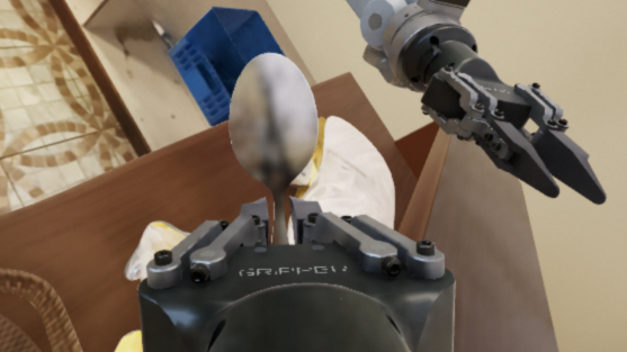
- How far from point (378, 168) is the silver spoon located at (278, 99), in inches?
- ~40.1 in
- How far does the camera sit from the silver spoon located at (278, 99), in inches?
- ~7.0 in
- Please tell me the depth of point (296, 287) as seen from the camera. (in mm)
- ~92 mm
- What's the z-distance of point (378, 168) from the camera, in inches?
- ~46.4 in
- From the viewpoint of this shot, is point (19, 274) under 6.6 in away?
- no
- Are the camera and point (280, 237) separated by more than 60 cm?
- no
